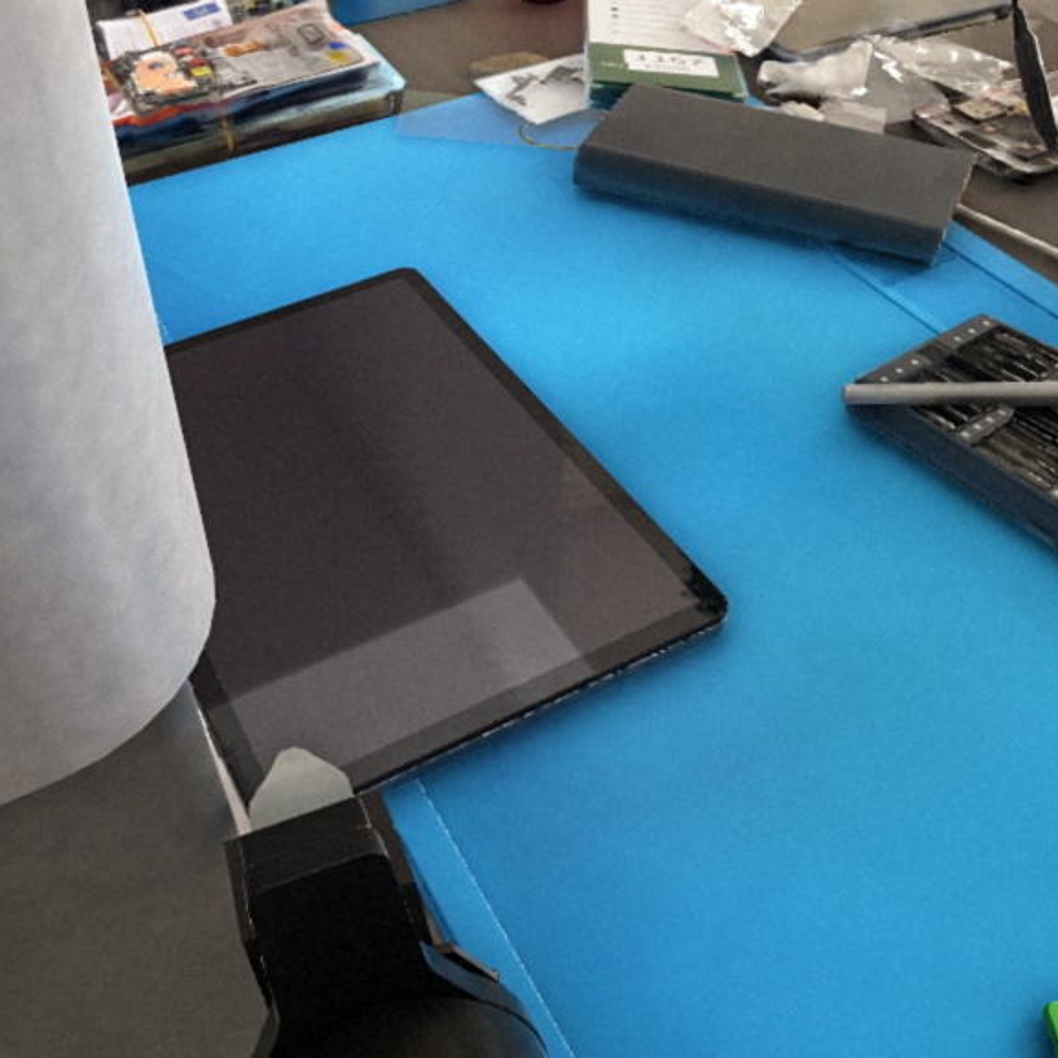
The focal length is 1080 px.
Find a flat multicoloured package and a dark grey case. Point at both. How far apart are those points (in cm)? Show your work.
Flat multicoloured package: pixel (322, 59), depth ≈ 60.1 cm
Dark grey case: pixel (781, 179), depth ≈ 50.1 cm
Difference across the image ≈ 24.1 cm
Depth difference = 60.1 - 50.1 = 10.0 cm
Straight-line distance = √(difference across the image² + depth difference²) = √(24.1² + 10.0²) = 26.1 cm
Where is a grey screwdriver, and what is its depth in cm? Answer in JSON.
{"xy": [1027, 395], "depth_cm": 39.2}
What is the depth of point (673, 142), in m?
0.527
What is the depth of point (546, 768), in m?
0.324
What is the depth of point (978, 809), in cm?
30.7
